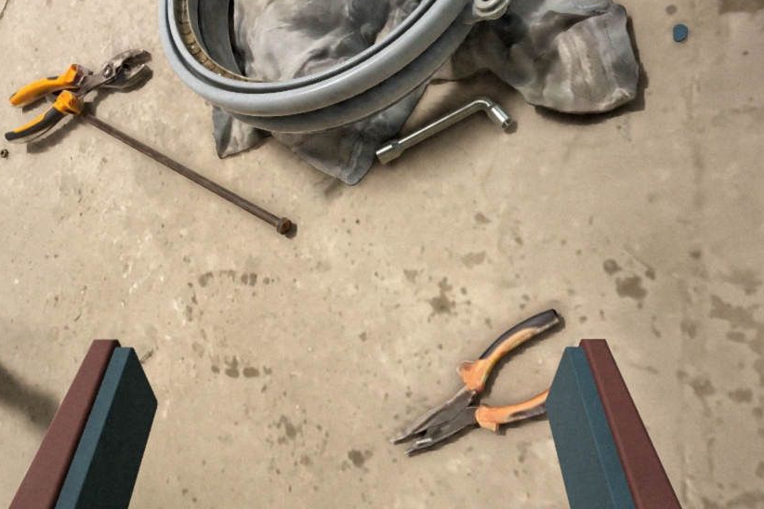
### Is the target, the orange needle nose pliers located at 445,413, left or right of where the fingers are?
right

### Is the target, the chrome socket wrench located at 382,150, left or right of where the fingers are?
right

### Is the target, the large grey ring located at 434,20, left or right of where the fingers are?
right

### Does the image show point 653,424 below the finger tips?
yes

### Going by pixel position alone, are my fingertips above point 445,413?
yes

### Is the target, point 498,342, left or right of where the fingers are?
right

